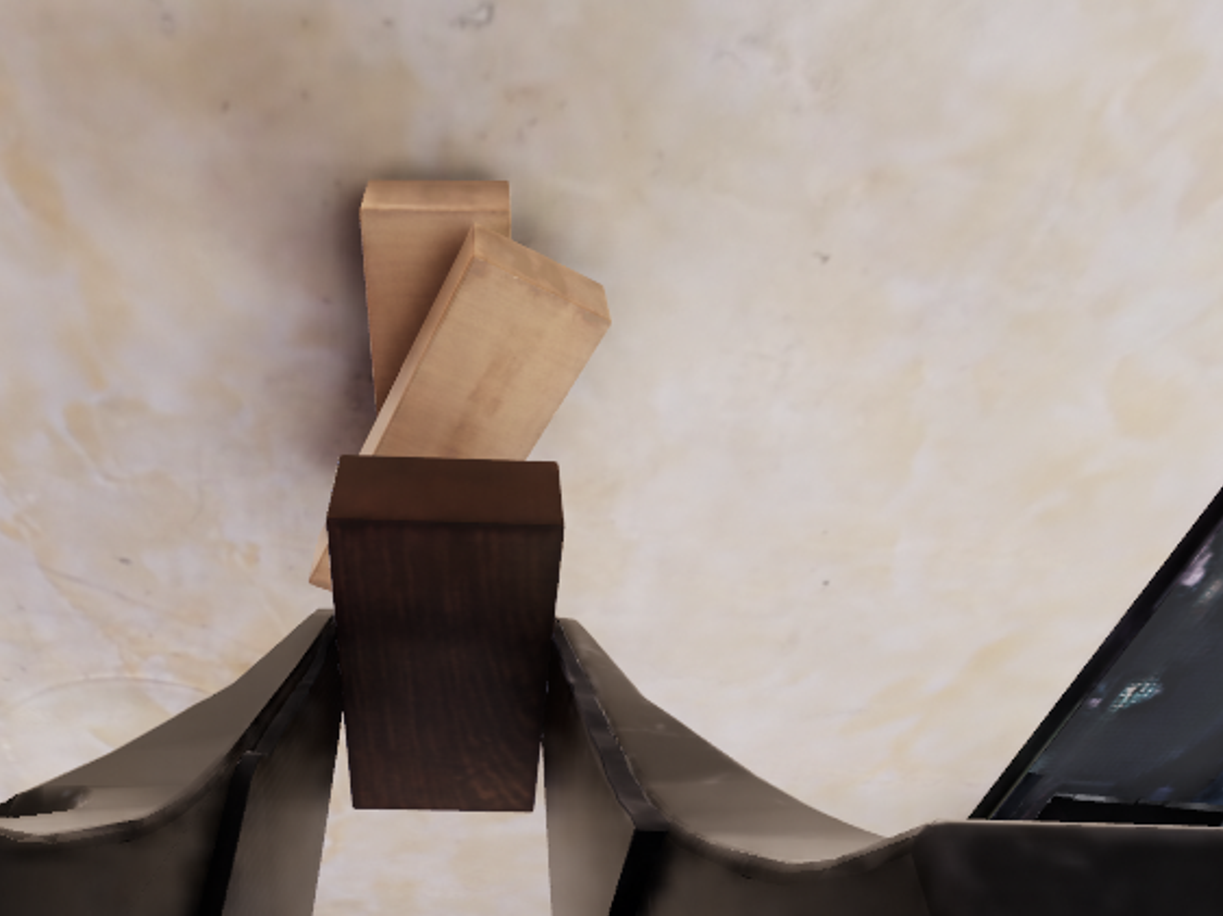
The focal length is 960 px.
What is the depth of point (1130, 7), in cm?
15.5
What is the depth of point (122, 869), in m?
0.06
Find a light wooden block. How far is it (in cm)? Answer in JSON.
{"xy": [512, 384], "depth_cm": 16.2}
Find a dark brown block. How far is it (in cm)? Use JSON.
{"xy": [453, 592], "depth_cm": 12.6}
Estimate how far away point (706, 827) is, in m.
0.07
